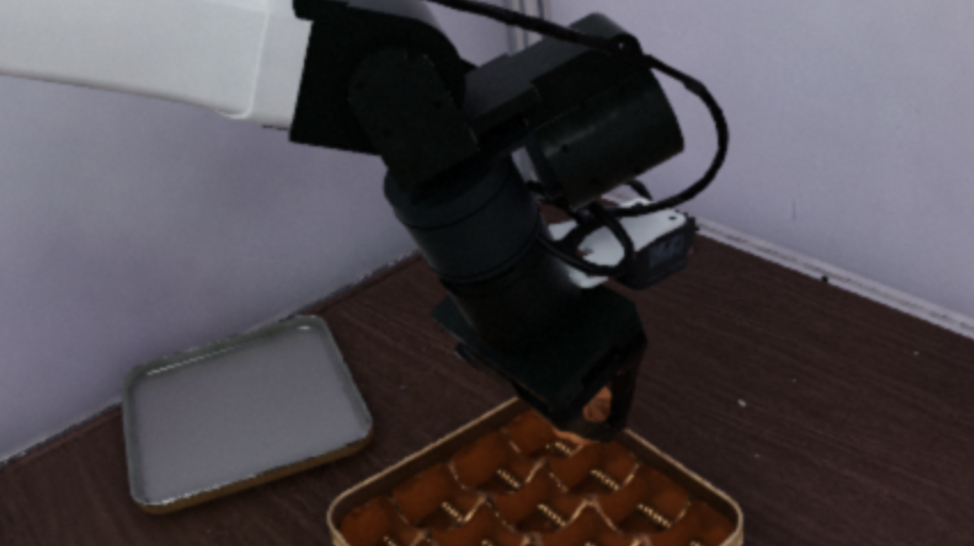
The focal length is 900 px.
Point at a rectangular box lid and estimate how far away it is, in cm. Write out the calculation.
Position in the image: (314, 400)
Edges: (125, 447), (352, 377)
Apparent span = √((352 − 125)² + (447 − 377)²) = 238 px
Actual span ≈ 19.3 cm
Depth = focal length × actual span ÷ apparent span = 900 × 19.3 ÷ 238 = 73.0 cm
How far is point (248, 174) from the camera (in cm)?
81.1
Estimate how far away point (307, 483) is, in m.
0.611
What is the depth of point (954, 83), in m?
0.618
